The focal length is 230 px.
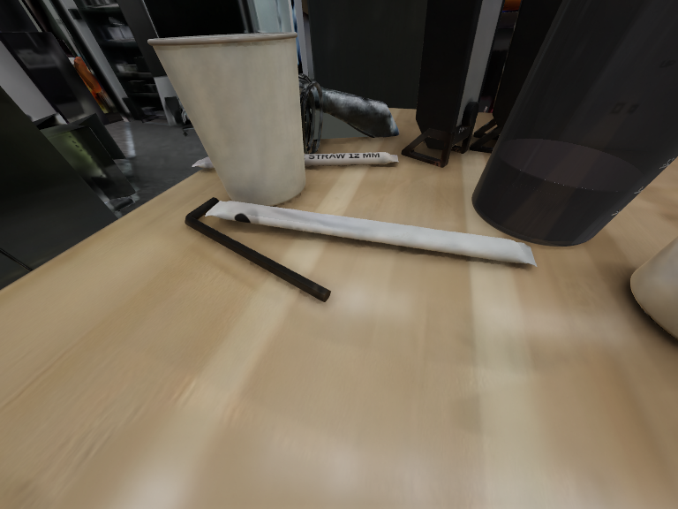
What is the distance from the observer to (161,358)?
0.398 ft

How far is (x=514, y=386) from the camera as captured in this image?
10.7cm

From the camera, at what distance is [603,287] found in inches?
5.68

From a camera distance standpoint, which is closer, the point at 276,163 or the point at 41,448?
the point at 41,448

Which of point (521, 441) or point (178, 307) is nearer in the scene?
point (521, 441)

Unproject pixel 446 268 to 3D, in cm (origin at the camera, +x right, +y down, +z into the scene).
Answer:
(7.5, 1.0, 15.9)

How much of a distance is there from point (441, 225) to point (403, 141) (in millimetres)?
195

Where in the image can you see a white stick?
[307,221]

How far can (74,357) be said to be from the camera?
12.3 cm

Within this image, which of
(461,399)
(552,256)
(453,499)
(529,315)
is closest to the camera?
(453,499)

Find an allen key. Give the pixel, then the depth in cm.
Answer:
(208,231), 18.5 cm

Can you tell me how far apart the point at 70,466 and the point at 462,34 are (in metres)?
0.362

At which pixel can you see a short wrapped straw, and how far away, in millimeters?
[365,160], 269 millimeters

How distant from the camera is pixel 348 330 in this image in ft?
0.425

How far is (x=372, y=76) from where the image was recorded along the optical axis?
629 millimetres

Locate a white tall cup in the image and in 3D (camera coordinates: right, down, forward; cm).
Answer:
(263,128), at (-5.6, -9.3, 17.0)

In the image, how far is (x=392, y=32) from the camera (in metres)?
0.561

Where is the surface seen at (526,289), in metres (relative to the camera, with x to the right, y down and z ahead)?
(0.119, 0.022, 0.145)

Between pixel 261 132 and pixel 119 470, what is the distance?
0.196 metres

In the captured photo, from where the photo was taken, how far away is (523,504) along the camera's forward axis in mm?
81

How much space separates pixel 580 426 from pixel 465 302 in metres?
0.066
